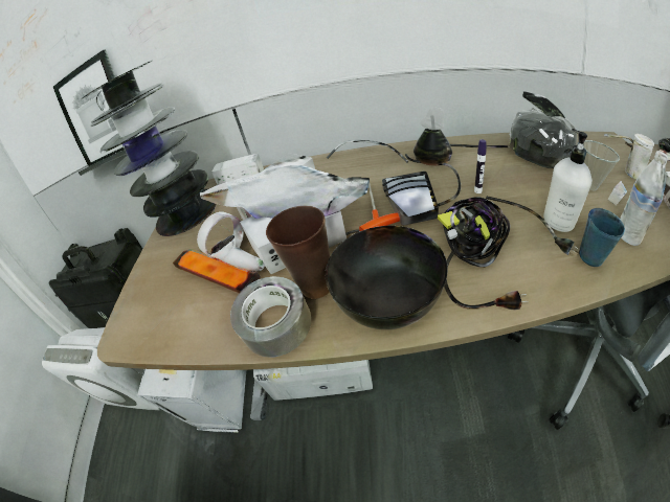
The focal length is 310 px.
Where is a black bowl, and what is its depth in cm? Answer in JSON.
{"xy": [395, 268], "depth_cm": 48.8}
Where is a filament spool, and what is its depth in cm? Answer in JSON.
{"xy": [183, 194], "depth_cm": 68.2}
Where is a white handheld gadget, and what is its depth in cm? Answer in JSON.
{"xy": [228, 248], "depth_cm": 53.3}
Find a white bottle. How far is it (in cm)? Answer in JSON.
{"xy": [566, 174], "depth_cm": 40.3}
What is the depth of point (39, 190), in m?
0.881
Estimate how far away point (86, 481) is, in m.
0.812
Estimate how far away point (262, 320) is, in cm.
47.1
